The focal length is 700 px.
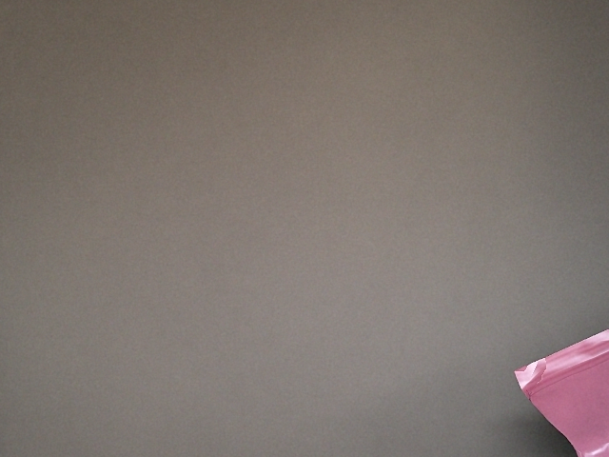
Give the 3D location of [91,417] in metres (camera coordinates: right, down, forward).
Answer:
(-0.071, 0.063, 0.235)

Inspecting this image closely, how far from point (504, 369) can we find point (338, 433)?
54 millimetres

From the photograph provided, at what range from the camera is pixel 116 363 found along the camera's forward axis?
240 millimetres

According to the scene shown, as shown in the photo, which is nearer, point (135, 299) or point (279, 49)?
point (135, 299)

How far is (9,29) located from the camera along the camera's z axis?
0.303 m

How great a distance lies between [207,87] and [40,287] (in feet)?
0.318

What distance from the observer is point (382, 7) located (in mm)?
262

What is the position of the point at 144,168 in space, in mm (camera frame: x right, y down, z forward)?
(-60, -23, 263)

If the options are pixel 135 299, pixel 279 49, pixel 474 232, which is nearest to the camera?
pixel 474 232

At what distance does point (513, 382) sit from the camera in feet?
0.681

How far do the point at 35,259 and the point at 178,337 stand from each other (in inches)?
2.64

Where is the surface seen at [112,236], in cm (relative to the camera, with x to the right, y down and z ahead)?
(-7.0, 0.3, 25.7)

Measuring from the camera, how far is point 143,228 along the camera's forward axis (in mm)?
255

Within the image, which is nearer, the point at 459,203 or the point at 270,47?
the point at 459,203

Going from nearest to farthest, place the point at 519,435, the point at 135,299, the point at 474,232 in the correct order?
the point at 519,435 → the point at 474,232 → the point at 135,299

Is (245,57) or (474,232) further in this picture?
(245,57)

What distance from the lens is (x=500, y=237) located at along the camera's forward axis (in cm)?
22.3

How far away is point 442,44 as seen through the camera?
25.0 cm

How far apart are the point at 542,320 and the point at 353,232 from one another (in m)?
0.066

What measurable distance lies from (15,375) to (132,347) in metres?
0.045

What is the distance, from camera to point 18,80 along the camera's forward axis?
292mm

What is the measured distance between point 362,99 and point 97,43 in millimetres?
116

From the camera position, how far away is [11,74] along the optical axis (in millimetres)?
294
